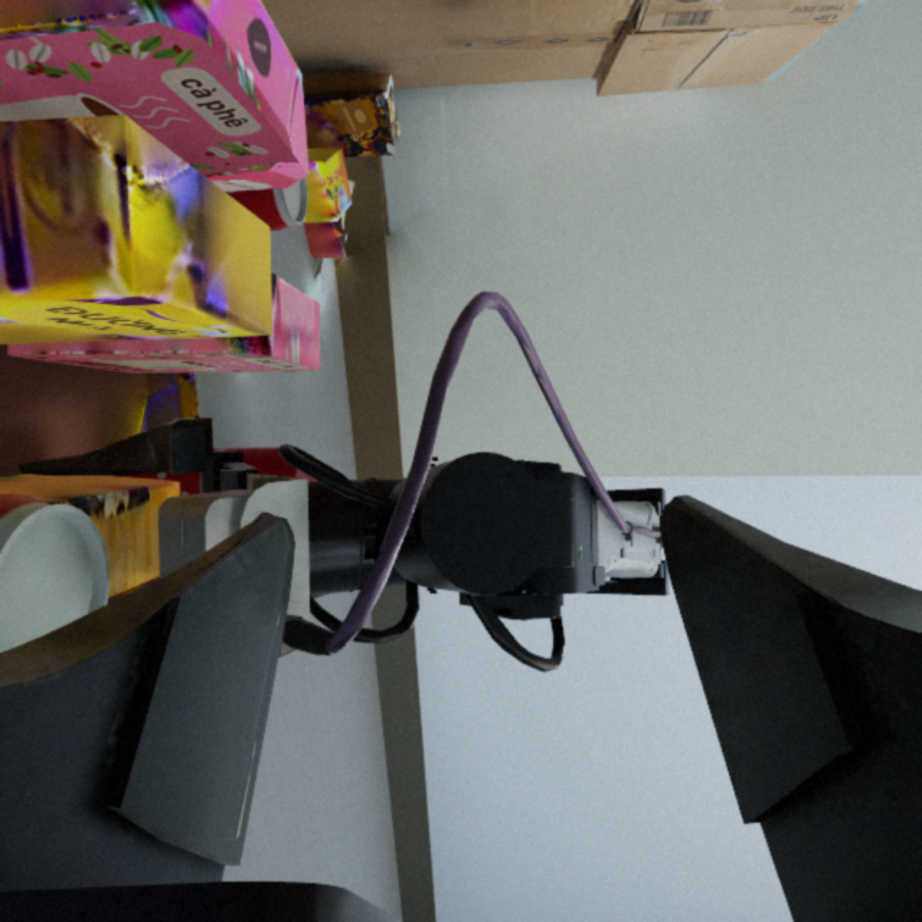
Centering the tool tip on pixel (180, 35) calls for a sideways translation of 0.09m to the left.
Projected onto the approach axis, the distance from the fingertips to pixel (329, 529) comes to 0.08m.
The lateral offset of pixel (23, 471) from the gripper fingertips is 0.21m to the left.
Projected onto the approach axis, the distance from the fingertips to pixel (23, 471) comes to 0.11m.
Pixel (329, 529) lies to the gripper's left.
